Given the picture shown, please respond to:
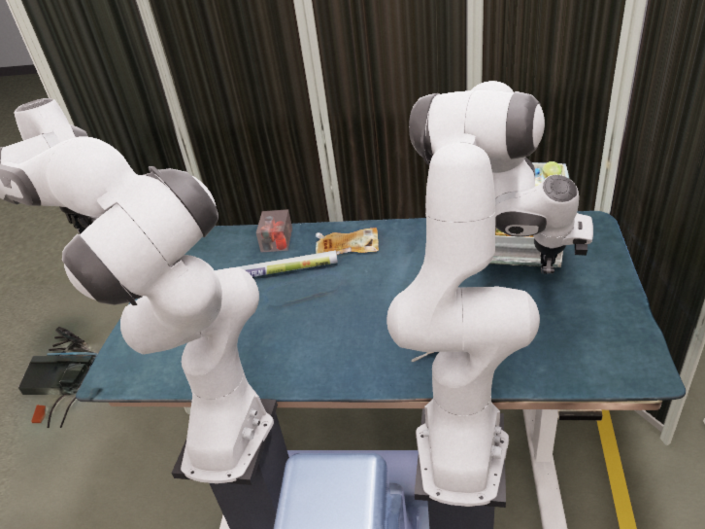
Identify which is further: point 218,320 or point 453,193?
point 218,320

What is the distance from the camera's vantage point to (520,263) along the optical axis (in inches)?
66.59

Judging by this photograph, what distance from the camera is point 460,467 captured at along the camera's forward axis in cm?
113.7

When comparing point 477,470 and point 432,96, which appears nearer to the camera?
point 432,96

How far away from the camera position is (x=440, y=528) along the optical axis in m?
1.376

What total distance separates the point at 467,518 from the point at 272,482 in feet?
1.463

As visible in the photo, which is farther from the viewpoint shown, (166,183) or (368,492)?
(368,492)

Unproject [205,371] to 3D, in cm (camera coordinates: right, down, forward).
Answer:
(-28.3, 20.6, 119.0)

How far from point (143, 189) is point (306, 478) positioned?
2.199ft

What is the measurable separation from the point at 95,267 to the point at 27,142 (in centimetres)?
43.3

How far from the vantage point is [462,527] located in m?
1.358

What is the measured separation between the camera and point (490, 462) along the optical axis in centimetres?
119.8

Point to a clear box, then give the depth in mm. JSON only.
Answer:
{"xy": [271, 232], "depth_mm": 1825}

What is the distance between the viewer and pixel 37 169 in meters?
0.919

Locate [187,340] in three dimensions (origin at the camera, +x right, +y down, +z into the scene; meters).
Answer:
(-0.302, 0.140, 1.134)

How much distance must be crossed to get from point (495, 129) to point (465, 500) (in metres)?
0.677

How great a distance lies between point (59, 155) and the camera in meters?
0.861

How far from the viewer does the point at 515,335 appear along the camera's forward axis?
100.4 cm

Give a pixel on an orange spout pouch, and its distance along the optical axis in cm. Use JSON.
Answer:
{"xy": [365, 242], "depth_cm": 182.2}
